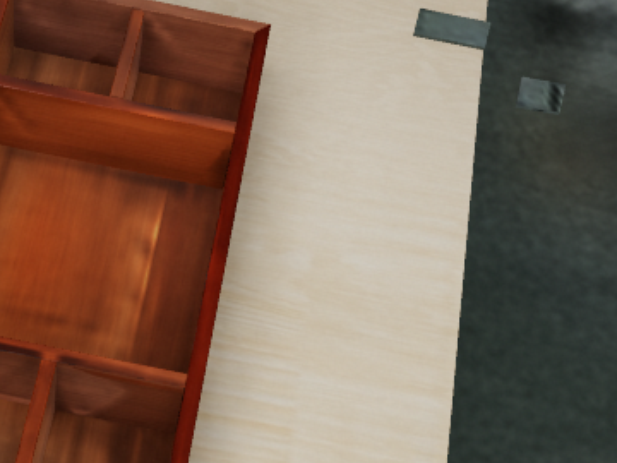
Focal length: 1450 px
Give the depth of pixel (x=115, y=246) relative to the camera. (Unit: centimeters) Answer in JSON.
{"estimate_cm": 68.0}
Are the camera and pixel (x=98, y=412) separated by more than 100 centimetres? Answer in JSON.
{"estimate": false}
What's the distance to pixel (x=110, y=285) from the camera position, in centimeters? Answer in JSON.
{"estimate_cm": 66.9}
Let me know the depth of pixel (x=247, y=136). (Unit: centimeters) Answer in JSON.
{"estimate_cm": 66.6}
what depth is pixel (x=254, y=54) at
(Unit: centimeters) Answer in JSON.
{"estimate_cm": 69.2}
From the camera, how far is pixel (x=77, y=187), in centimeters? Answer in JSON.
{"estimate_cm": 69.4}
